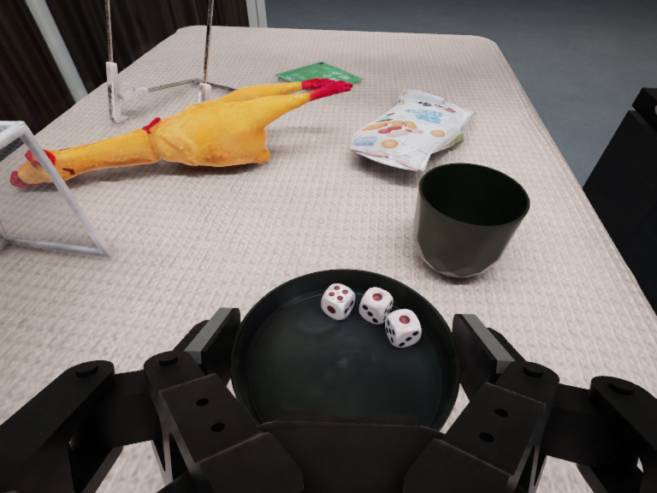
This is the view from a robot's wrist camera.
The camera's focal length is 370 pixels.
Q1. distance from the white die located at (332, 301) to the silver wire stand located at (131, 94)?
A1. 0.450 metres

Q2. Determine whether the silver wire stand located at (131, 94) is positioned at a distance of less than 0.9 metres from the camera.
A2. yep

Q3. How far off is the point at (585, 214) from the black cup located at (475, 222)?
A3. 0.122 metres

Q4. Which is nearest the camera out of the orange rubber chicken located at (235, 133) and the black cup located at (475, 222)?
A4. the black cup

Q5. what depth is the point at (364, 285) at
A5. 0.168 metres

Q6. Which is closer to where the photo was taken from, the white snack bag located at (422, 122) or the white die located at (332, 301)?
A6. the white die

